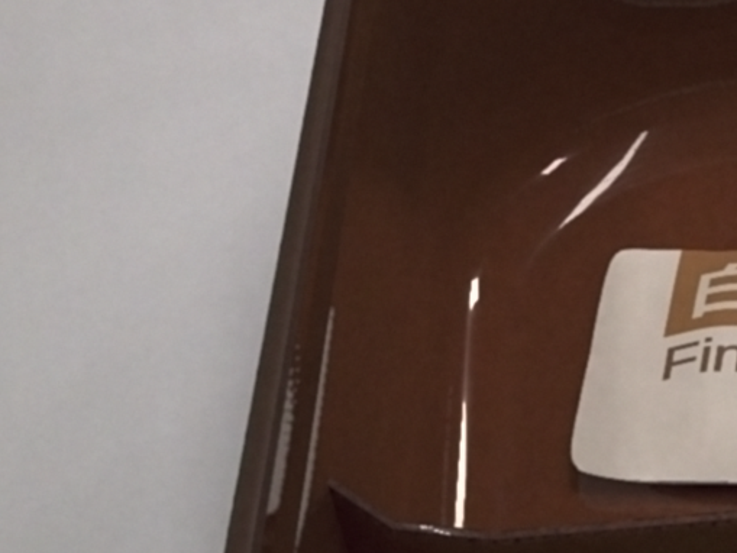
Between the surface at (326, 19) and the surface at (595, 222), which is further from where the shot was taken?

The surface at (595, 222).

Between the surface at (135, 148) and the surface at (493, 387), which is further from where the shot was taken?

The surface at (135, 148).

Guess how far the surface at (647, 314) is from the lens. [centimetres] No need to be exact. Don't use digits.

Thirty-three centimetres.

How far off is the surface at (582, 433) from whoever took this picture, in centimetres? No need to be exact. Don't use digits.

Thirty-one centimetres.

